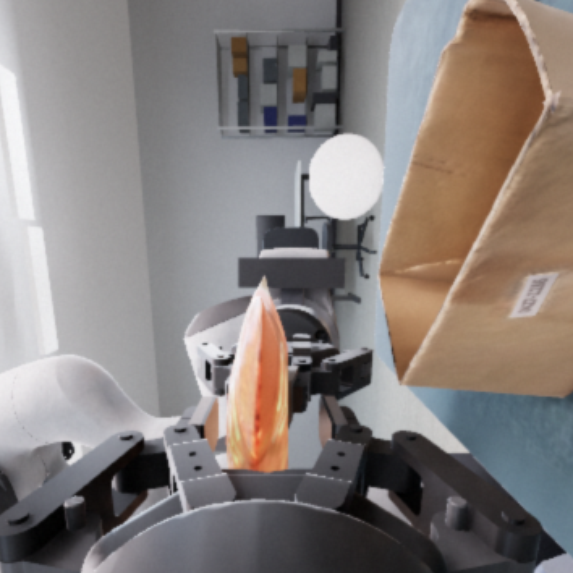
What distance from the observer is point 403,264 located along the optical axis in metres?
0.423

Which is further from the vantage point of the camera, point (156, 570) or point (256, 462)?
point (256, 462)

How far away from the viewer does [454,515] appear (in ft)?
0.328

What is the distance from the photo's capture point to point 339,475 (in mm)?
104

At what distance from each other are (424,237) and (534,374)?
15.3 centimetres

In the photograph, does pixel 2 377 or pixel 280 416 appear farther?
pixel 2 377

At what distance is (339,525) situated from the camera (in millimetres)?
57

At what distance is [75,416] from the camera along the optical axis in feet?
1.474

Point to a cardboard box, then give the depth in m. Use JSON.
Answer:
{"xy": [509, 191], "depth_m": 0.205}

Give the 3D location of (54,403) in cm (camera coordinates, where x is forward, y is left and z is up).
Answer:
(44.7, 27.6, -14.1)

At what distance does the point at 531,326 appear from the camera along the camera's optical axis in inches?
10.92

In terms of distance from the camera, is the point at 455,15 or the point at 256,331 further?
the point at 455,15

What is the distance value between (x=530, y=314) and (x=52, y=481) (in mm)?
279

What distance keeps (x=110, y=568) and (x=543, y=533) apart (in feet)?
2.229

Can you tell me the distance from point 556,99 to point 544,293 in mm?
123

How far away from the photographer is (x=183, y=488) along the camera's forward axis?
0.092 meters

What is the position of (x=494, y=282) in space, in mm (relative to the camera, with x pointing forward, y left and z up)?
(247, -122, -1)

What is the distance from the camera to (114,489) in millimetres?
134
